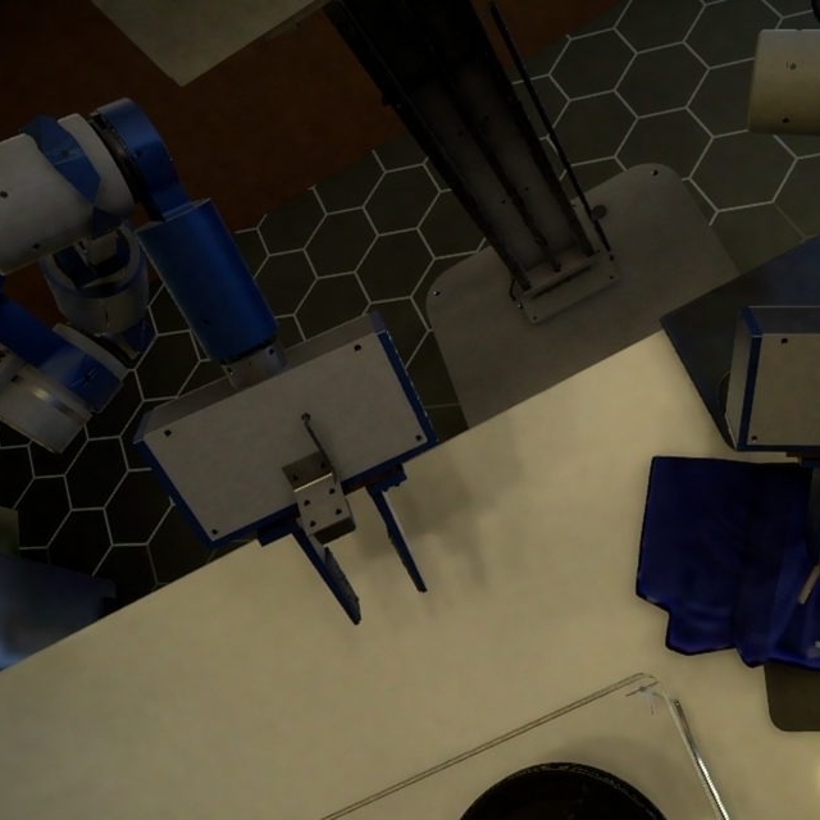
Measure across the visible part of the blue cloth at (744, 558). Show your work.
Actual size ~ 15.2 cm
Edges: (740, 655), (749, 461)
Size in the image = sqrt((749 - 740)**2 + (655 - 461)**2) = 194 px
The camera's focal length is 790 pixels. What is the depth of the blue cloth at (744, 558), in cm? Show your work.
Distance = focal length * actual size / size in the image = 790 * 15.2 / 194 = 61.9 cm
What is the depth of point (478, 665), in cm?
67.8
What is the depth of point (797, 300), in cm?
67.5
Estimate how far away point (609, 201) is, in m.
1.418
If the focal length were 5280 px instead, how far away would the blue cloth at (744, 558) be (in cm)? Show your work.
Distance = focal length * actual size / size in the image = 5280 * 15.2 / 194 = 413.7 cm
